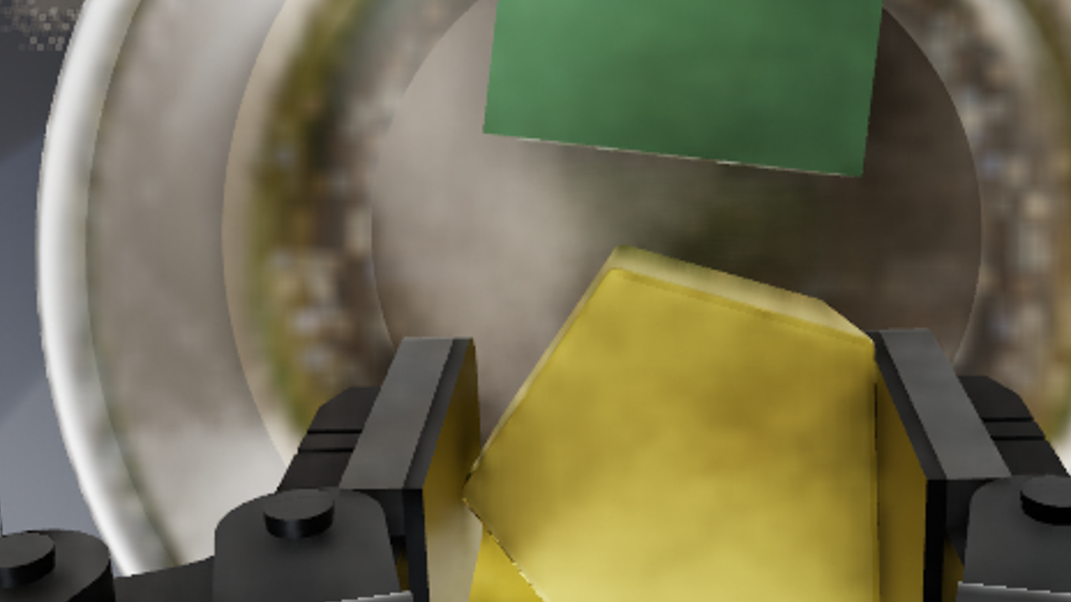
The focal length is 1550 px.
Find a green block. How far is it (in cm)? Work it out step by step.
Position in the image: (631, 65)
Endpoints: (496, 5), (876, 49)
Size in pixels = √((876 − 496)² + (49 − 5)²) = 383 px
Actual size ≈ 3.9 cm
Depth = focal length × actual size ÷ size in pixels = 1550 × 3.9 ÷ 383 = 15.8 cm
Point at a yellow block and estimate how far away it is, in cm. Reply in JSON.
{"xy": [665, 503], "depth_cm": 14.3}
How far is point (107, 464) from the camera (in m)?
0.15
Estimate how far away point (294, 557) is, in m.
0.11
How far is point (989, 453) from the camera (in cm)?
12.3
